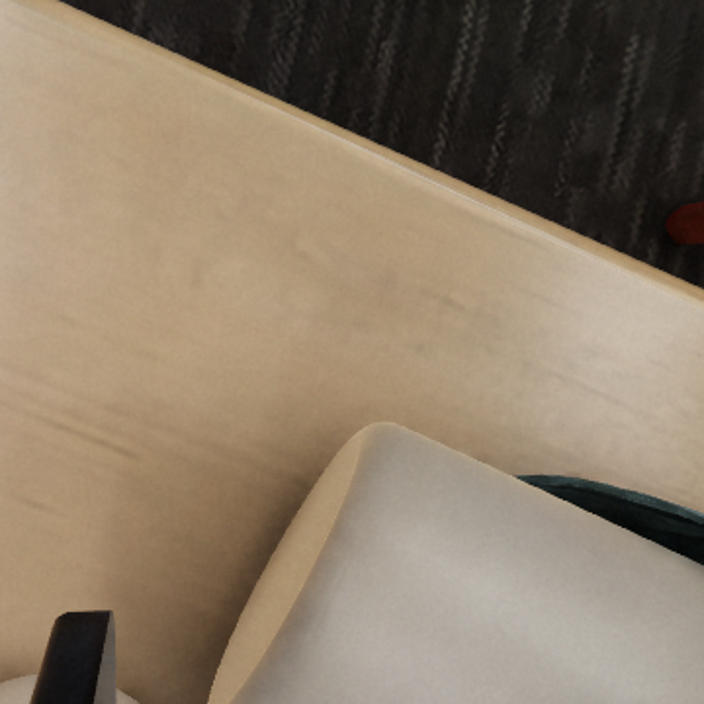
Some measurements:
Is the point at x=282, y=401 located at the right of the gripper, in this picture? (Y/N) N
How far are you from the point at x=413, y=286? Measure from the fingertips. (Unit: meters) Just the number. 0.178
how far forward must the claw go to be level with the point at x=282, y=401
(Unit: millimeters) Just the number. 169
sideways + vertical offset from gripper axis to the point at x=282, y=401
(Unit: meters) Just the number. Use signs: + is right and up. (-0.015, -0.023)
